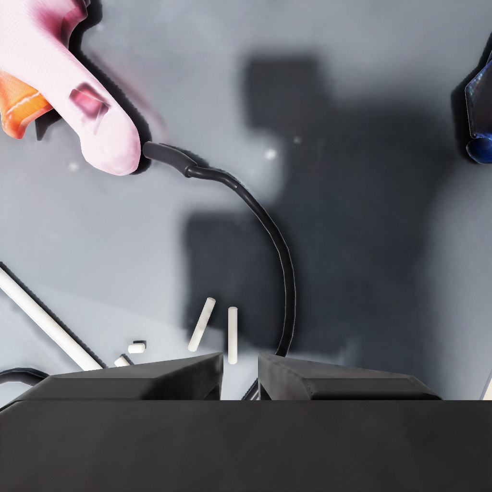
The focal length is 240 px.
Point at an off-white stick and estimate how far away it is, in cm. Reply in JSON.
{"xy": [205, 315], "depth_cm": 12.1}
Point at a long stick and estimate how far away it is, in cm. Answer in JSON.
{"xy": [15, 296], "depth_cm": 12.1}
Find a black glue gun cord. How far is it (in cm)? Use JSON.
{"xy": [185, 166], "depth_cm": 10.5}
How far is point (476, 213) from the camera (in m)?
0.12
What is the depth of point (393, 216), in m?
0.12
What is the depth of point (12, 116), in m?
0.11
